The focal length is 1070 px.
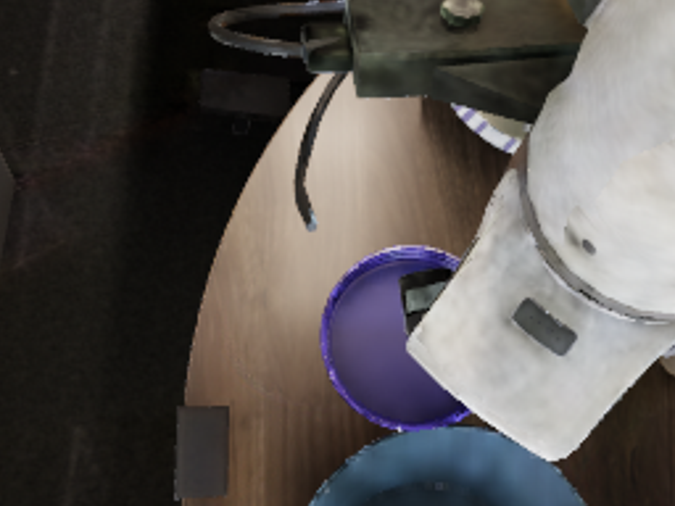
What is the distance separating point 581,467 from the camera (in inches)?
25.15

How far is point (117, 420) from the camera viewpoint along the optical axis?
5.441 feet

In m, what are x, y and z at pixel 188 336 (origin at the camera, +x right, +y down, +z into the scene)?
(-0.230, 0.130, 1.704)

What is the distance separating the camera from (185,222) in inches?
68.95

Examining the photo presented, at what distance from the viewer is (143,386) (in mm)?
1676

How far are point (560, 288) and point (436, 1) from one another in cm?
13.0

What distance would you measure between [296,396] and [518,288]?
31.8 cm

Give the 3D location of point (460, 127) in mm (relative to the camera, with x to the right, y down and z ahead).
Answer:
(79, -81, 685)

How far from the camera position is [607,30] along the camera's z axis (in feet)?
0.844

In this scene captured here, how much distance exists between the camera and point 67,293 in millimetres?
1700

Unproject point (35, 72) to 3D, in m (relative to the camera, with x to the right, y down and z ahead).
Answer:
(-0.480, -0.290, 1.787)

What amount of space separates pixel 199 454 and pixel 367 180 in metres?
0.194

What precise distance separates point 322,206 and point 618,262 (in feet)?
1.224

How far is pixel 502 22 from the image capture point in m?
0.392

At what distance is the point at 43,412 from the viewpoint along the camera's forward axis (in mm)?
1649

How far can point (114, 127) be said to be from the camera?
1778mm
